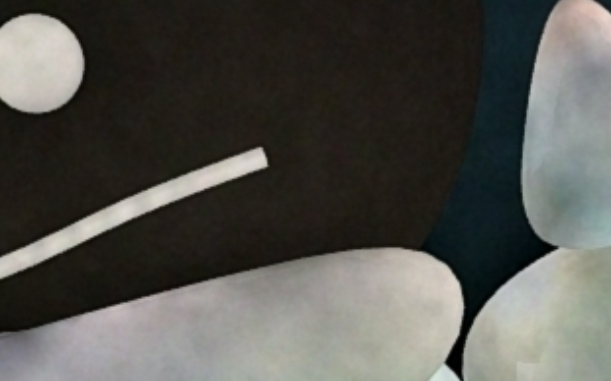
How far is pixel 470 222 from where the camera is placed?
0.168 metres

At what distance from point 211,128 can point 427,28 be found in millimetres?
19

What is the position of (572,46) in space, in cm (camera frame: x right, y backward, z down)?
(2.2, -12.1, -1.2)

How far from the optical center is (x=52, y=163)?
9.5cm

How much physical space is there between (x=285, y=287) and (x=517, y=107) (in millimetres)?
84

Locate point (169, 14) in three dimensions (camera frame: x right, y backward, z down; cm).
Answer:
(-0.9, -9.4, -1.2)

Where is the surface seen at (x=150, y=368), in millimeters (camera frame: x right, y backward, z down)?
(-10, -89, 11)

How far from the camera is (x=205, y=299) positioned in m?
0.089

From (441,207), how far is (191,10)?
0.031 meters

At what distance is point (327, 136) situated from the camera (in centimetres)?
10.0

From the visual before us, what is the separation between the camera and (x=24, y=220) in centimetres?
9.7

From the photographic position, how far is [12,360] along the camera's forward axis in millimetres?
92

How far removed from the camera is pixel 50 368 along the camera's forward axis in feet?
0.299

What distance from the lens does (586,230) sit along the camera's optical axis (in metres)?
0.122

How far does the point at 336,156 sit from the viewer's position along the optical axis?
101 mm
